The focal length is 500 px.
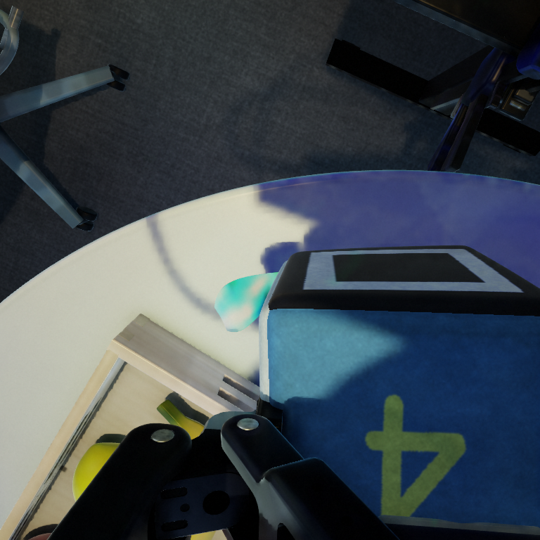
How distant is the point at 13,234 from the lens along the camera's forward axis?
146.3cm

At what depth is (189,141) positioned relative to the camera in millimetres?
1371

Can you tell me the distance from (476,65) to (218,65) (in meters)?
0.72

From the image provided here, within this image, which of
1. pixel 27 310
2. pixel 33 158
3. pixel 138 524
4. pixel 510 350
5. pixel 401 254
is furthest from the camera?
pixel 33 158

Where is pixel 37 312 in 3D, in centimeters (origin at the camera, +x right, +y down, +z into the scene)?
(-16.7, 3.1, 36.3)

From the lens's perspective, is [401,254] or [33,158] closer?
[401,254]

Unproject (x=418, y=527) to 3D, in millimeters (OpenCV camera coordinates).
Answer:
(26, 45, 88)

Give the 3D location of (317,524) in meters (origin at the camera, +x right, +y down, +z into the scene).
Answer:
(0.007, 0.040, 0.079)

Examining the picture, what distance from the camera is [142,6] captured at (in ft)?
4.27

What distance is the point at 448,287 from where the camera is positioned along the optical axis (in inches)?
5.22

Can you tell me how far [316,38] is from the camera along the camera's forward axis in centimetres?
129.2

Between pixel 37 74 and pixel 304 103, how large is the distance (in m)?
0.72

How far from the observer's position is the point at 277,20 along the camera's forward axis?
1288mm

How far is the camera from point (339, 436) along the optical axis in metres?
0.13

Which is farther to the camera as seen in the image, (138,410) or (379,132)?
(379,132)

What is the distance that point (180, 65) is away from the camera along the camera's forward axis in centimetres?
132.9

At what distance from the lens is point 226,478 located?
0.357 ft

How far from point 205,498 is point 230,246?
243 mm

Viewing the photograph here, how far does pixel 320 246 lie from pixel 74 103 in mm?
1253

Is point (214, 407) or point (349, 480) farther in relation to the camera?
point (214, 407)

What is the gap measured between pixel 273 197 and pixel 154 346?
12.5 cm

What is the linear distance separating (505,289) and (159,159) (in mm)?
1344

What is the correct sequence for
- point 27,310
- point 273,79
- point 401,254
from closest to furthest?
point 401,254 → point 27,310 → point 273,79
